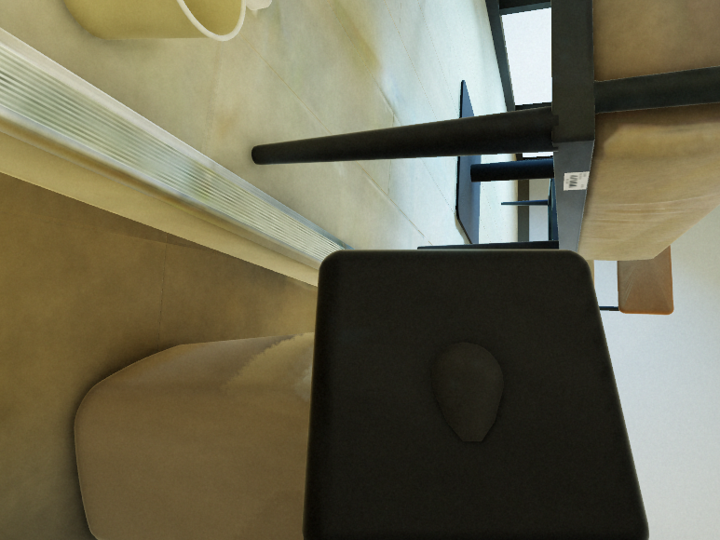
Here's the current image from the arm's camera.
**Question:** is the surface at (446, 176) behind the surface at (139, 527) depth-wise
A: Yes
B: No
**Answer:** A

**Question:** Can you tell how far the surface at (27, 302) is from the camera?
A: 13.8 in
B: 6.9 in
C: 9.8 in
**Answer:** A

**Question:** Estimate the camera's range to the furniture at (696, 61).
A: 13.0 in
B: 18.8 in
**Answer:** A

**Question:** dist the surface at (655, 151) to the furniture at (696, 61)?
A: 2.5 in
B: 0.7 in
C: 0.4 in
D: 1.4 in
**Answer:** A

